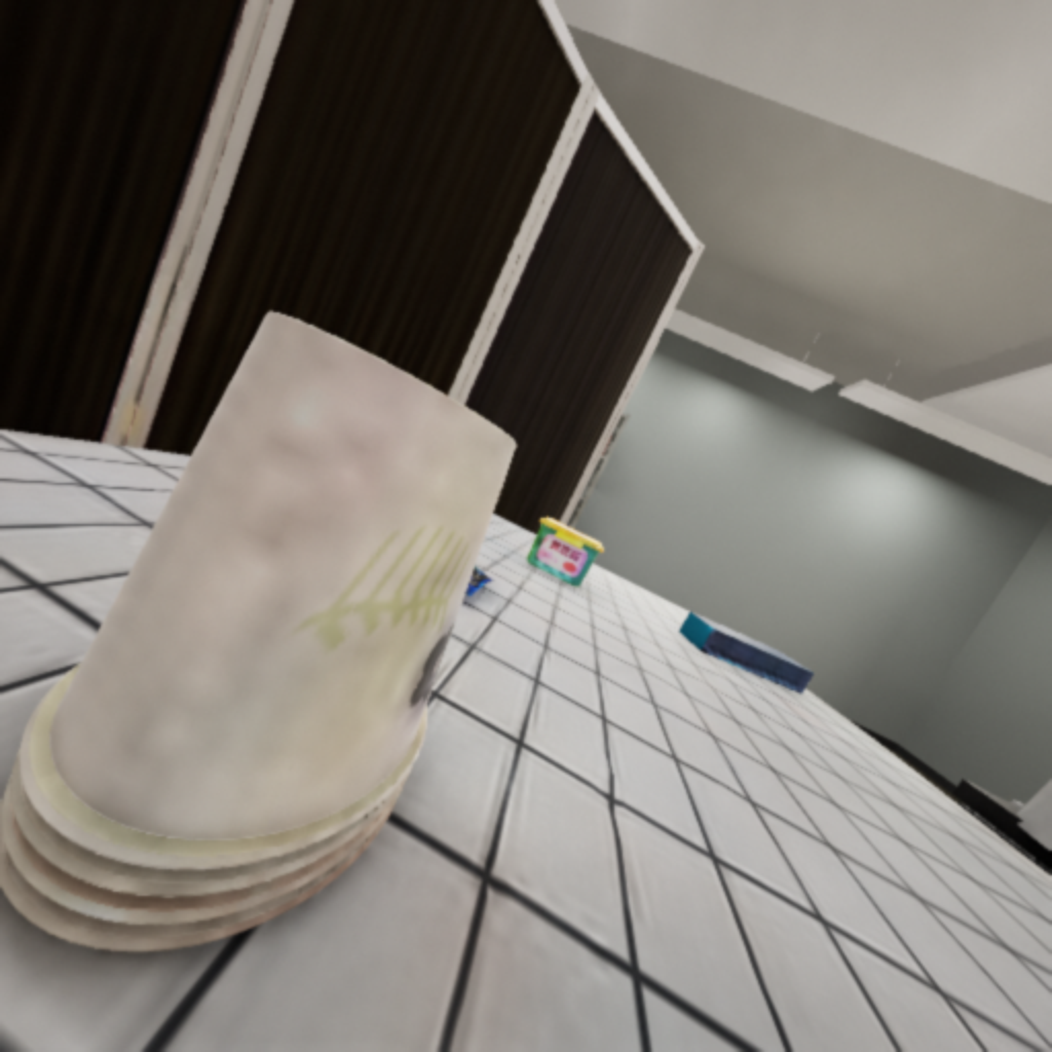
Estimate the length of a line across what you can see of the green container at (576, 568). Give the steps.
Physical size: about 7.7 cm
Opposite edges: (534, 542), (589, 570)
Size in pixels = sqrt((589 - 534)^2 + (570 - 542)^2) = 62 px
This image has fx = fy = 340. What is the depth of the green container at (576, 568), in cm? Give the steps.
Depth = focal length * physical size / size in pixels = 340 * 7.7 / 62 = 42.2 cm
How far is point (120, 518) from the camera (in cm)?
14.5
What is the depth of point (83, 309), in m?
0.466
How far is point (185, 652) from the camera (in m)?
0.049
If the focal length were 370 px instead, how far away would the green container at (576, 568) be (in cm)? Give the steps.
Depth = focal length * physical size / size in pixels = 370 * 7.7 / 62 = 46.0 cm
